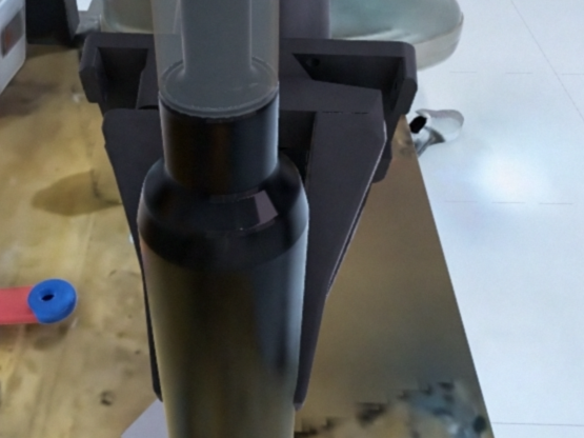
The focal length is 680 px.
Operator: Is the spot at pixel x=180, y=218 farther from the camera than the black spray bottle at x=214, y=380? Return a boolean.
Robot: false
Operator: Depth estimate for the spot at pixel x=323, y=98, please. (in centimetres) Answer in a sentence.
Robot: In this image, the depth of the spot at pixel x=323, y=98 is roughly 19.5 centimetres.
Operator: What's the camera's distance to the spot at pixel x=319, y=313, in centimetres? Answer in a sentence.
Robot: The range from the camera to the spot at pixel x=319, y=313 is 18.5 centimetres.
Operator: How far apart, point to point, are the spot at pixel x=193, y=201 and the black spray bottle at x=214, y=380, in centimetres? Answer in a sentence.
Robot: The vector from the spot at pixel x=193, y=201 to the black spray bottle at x=214, y=380 has a length of 4.8 centimetres.
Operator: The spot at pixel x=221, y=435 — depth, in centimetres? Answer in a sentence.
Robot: The estimated depth of the spot at pixel x=221, y=435 from the camera is 17.2 centimetres.
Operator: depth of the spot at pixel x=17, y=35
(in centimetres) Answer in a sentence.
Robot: The depth of the spot at pixel x=17, y=35 is 46.7 centimetres.
